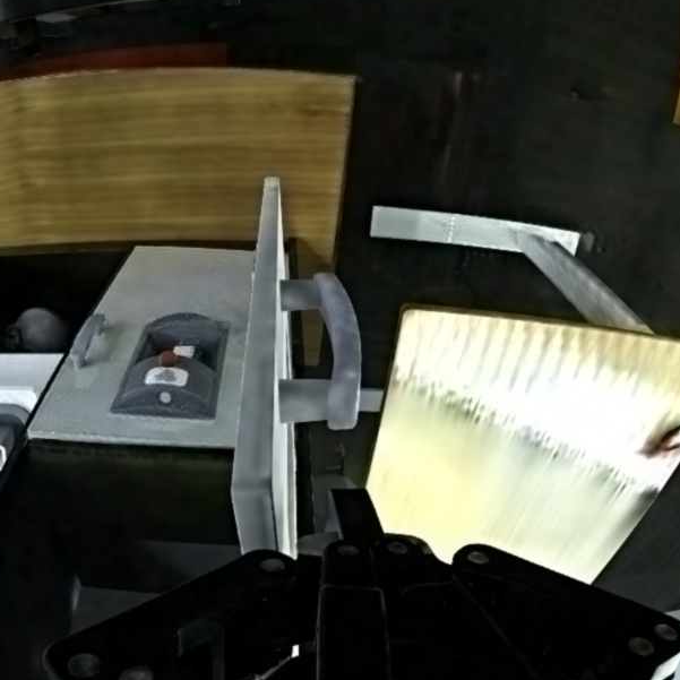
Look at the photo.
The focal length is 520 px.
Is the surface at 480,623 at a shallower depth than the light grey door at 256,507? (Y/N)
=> Y
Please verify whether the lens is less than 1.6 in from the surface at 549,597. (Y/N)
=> N
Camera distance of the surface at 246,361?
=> Roughly 5.9 in.
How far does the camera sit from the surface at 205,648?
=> About 3.3 in from the camera.
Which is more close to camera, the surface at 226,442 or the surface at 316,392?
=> The surface at 316,392 is closer.
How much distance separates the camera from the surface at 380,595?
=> It's 3.4 in away.
